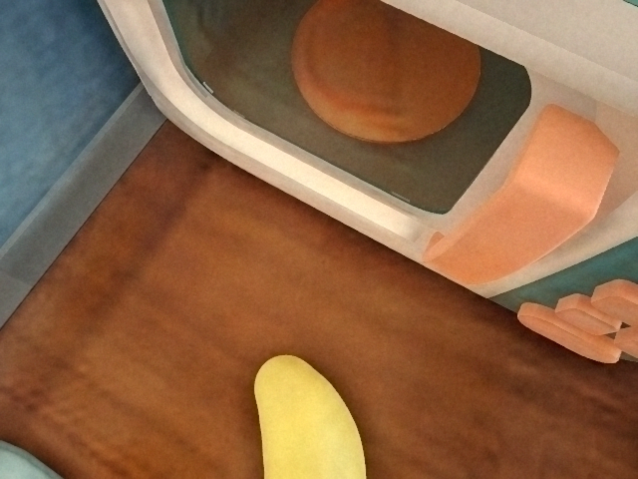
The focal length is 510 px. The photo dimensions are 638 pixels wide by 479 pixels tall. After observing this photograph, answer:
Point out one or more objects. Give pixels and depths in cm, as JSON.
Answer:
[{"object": "yellow banana", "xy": [287, 407], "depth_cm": 17.8}]

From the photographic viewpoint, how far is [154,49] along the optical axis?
0.558ft

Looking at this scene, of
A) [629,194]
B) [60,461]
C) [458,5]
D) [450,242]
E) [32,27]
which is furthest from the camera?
[60,461]

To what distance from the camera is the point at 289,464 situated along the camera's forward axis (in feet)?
0.563

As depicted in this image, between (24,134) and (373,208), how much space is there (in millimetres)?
135

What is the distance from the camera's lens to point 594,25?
8.2cm

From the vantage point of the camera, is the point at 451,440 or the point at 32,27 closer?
the point at 32,27

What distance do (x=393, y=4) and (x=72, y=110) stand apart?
0.165 metres

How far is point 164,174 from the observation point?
23.0 centimetres

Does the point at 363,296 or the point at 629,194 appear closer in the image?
the point at 629,194

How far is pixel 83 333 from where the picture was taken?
0.210 metres

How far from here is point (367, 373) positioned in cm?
20.7

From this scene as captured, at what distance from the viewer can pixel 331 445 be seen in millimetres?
173

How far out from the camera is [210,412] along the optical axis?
202 millimetres

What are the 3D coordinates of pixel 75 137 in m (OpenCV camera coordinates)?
(-0.106, -0.044, 0.220)

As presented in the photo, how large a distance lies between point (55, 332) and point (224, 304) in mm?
70

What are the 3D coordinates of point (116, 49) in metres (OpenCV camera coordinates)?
(-0.085, -0.080, 0.214)

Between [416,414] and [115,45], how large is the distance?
0.641 feet
